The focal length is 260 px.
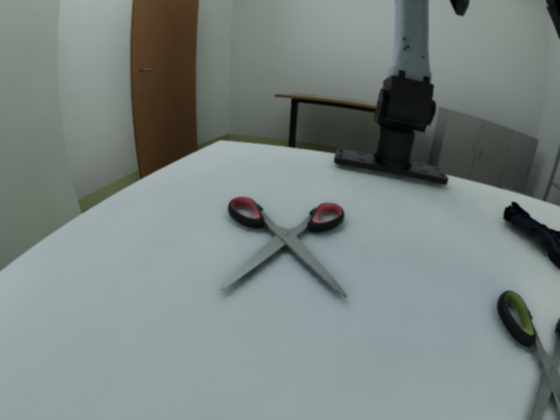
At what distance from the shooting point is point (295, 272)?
186mm

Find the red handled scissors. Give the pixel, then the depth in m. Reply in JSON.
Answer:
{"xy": [262, 218], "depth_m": 0.233}

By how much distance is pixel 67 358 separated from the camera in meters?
0.097

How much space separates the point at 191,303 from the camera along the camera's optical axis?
0.153 m

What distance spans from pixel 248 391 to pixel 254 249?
118 millimetres

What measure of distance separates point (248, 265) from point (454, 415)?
0.165 m

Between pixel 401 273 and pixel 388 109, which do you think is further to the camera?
pixel 388 109

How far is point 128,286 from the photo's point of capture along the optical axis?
157mm

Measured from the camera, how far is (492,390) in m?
0.088

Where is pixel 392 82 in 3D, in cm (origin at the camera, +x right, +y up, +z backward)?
(15.9, 18.0, -31.3)

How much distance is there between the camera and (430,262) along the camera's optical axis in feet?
0.652

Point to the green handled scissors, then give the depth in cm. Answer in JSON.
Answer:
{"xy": [520, 335], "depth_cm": 10.9}

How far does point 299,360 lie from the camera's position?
12.2 centimetres

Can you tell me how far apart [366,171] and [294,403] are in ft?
1.214

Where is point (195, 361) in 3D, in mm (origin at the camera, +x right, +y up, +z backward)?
(-44, -80, -116)

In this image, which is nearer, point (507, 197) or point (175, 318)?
point (175, 318)

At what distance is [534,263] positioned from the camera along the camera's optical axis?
0.189m

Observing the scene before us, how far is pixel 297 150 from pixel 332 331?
400mm

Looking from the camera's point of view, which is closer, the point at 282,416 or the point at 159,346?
the point at 282,416
